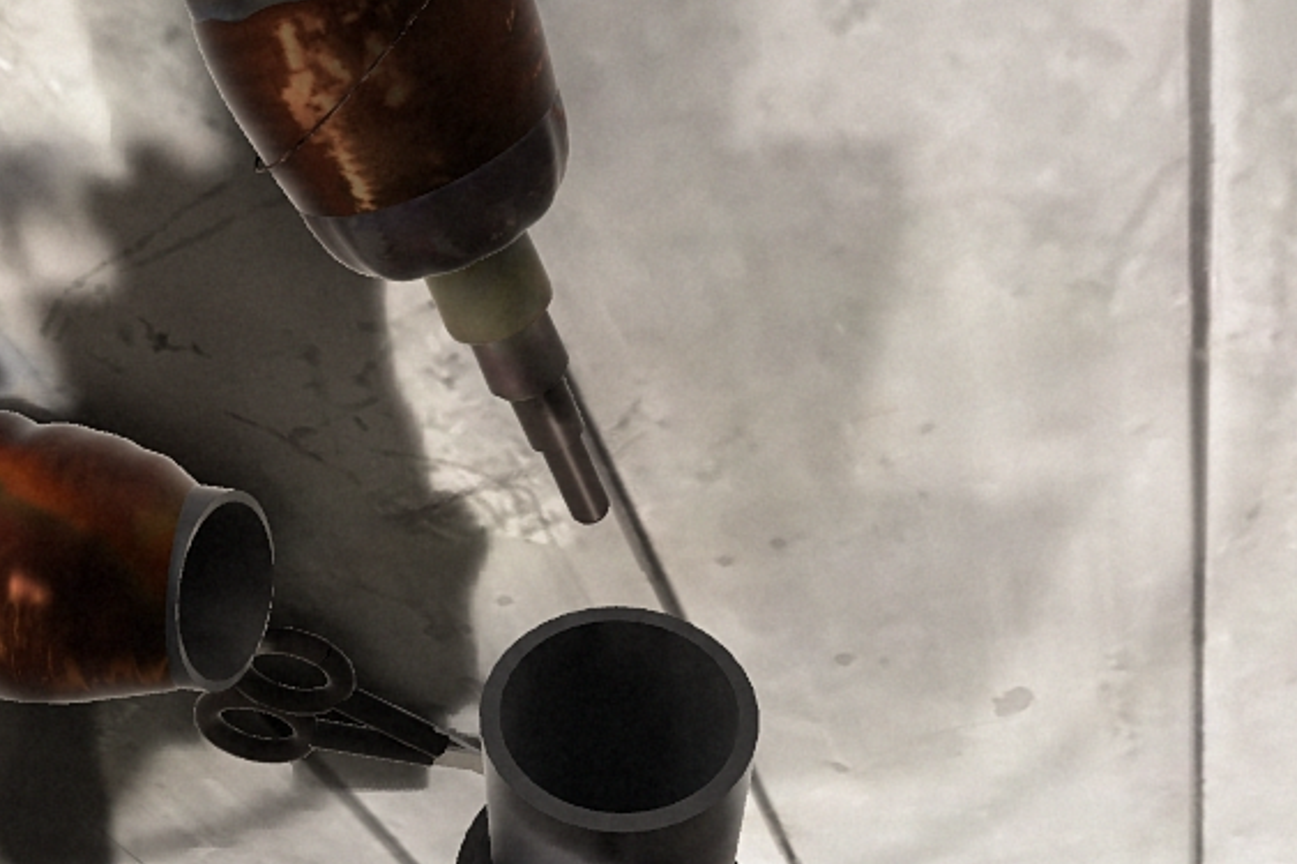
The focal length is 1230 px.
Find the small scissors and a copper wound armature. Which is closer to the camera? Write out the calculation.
Small scissors: at (397, 731), depth: about 24.7 cm
Copper wound armature: at (353, 26), depth: about 11.5 cm
Compare the depths: 11.5 < 24.7
Answer: copper wound armature
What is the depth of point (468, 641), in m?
0.24
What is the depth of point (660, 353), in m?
0.19
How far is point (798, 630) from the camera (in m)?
0.23
